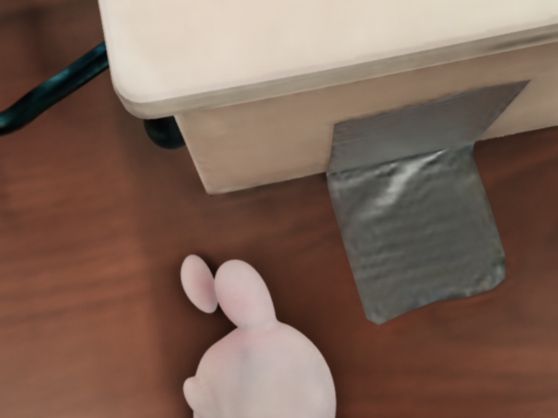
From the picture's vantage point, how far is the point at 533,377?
0.659 ft

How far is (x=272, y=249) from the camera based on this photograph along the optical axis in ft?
0.677

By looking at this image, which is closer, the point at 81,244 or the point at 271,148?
the point at 271,148

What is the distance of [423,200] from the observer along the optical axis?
0.210 metres

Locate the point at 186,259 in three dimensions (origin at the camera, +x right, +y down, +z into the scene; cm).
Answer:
(-2.9, 1.6, 19.9)

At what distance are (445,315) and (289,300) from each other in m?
0.050

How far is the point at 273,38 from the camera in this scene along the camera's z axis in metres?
0.108

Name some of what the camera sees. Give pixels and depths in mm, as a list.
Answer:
- drawer [15, 123]: 170 mm
- pink rabbit [230, 382]: 176 mm

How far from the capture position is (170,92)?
0.346 feet

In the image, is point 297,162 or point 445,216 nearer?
point 297,162

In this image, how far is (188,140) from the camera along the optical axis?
14.7cm

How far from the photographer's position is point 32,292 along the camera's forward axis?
202mm

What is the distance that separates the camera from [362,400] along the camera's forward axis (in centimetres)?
19.8

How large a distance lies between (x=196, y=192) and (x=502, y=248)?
10.1 centimetres

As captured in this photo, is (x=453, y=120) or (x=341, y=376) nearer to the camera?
(x=453, y=120)

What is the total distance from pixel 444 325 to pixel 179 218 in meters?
0.091

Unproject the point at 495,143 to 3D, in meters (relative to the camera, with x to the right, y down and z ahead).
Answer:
(0.073, -0.022, 0.214)

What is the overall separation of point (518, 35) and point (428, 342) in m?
0.117
